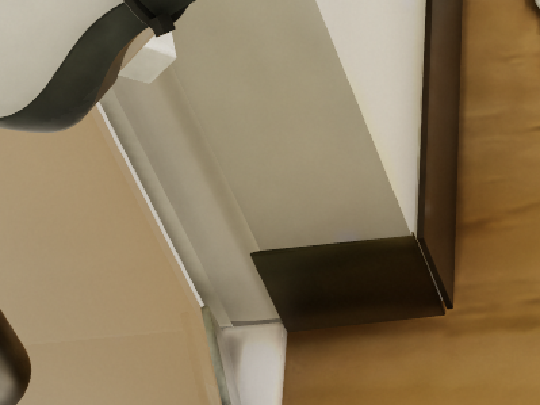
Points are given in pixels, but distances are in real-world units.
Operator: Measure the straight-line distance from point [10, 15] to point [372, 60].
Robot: 1.43 m
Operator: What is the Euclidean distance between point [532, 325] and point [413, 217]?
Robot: 0.14 m
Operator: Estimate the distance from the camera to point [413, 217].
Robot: 2.58 m
